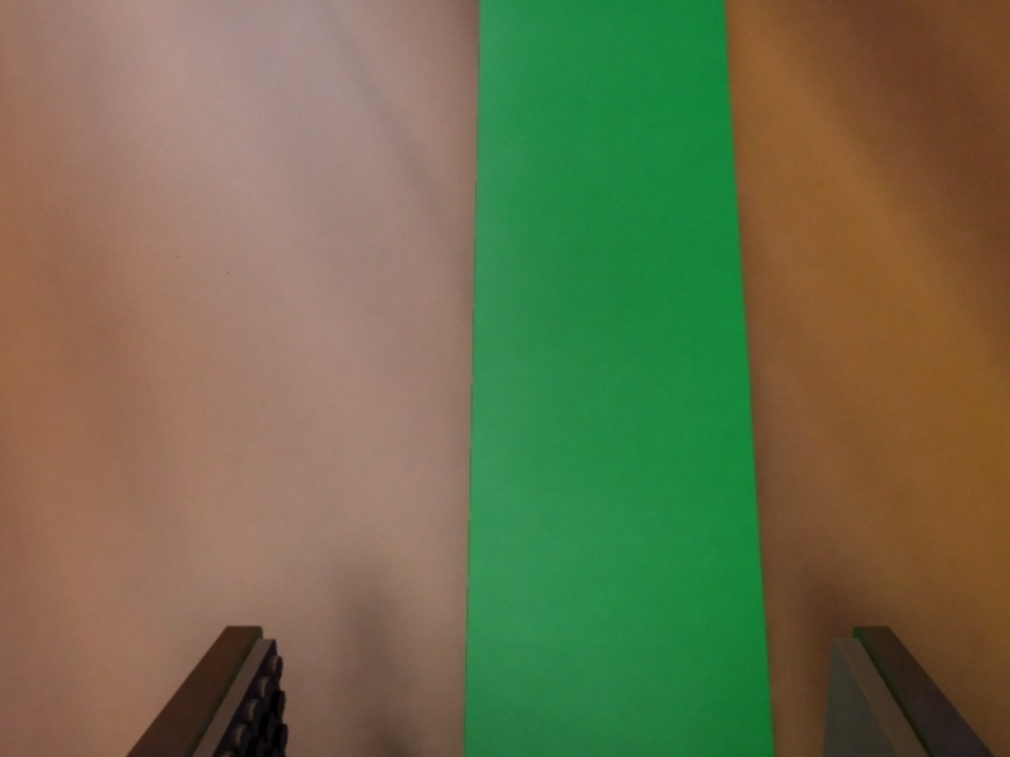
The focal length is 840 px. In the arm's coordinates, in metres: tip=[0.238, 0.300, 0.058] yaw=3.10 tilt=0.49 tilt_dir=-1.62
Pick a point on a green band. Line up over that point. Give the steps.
Green band: at (585, 478)
Spot straight below the gripper: (554, 639)
Gap right in the picture ≈ 0.005 m
Gap up in the picture ≈ 0.027 m
Picture right, in the arm's axes = (cos(yaw), sin(yaw)) = (cos(3.10), sin(3.10)) = (-0.999, 0.042)
Picture up, in the arm's axes = (-sin(yaw), cos(yaw)) = (-0.042, -0.999)
Move = gap right · picture right + gap up · picture up = 0.005 · (-0.999, 0.042) + 0.027 · (-0.042, -0.999) = (-0.006, -0.027) m
New position = tip + move = (0.238, 0.300) + (-0.006, -0.027) = (0.232, 0.273) m
Length of the move = √((-0.006)² + (-0.027)²) = 0.028 m
Lined up before the move (within 0.02 m)? 0.028 ≥ 0.02, so no
